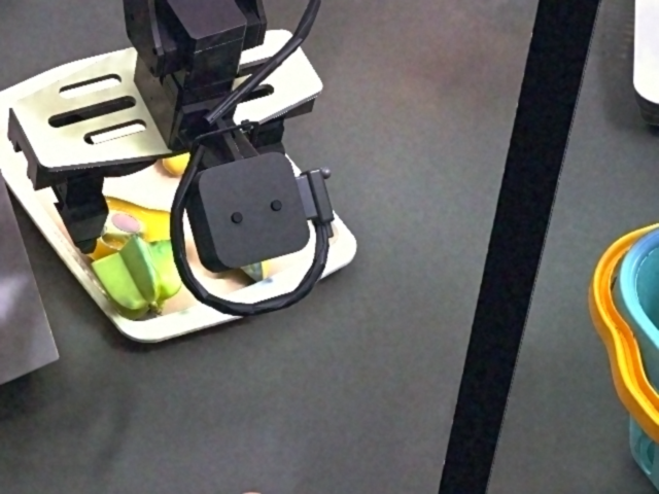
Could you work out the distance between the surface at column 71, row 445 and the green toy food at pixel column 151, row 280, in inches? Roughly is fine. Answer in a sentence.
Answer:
The distance separating the surface at column 71, row 445 and the green toy food at pixel column 151, row 280 is roughly 4 inches.
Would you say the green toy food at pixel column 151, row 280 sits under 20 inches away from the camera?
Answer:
nope
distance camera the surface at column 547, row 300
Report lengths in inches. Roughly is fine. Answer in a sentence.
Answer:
Along the camera's viewing axis, the surface at column 547, row 300 is 45 inches out.
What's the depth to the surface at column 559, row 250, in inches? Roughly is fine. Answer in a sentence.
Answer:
The estimated depth of the surface at column 559, row 250 from the camera is 46 inches.
